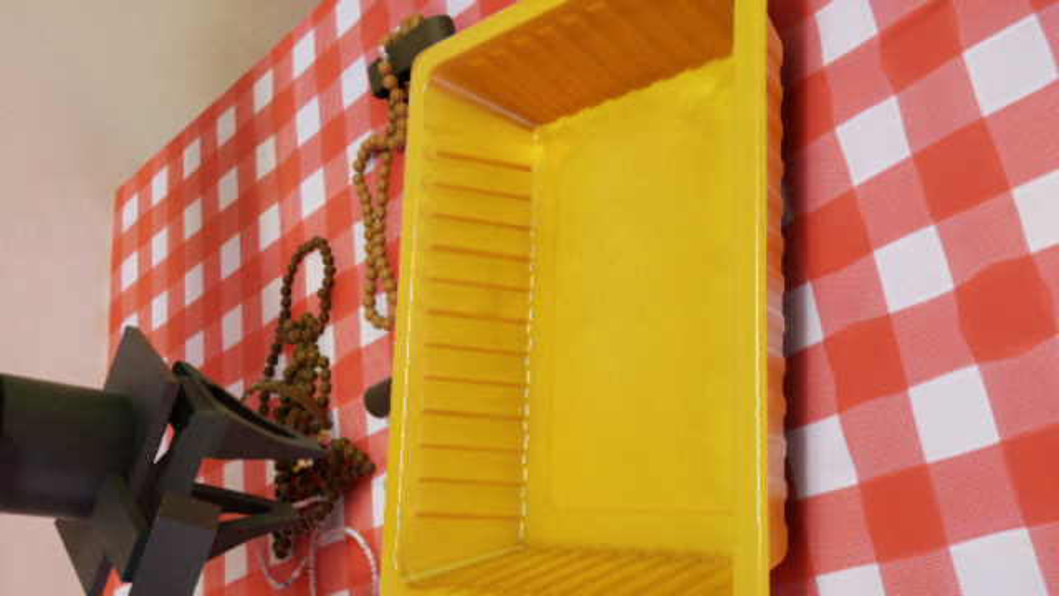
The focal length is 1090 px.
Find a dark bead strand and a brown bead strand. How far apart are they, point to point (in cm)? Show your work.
Dark bead strand: at (321, 242), depth ≈ 66.8 cm
Brown bead strand: at (374, 265), depth ≈ 62.6 cm
Gap across the image ≈ 4.1 cm
Depth gap = 66.8 − 62.6 = 4.2 cm
Straight-line distance = √(gap across the image² + depth gap²) = √(4.1² + 4.2²) = 5.9 cm
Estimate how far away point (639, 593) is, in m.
0.387
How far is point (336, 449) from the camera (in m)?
0.607
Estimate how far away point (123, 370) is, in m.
0.492
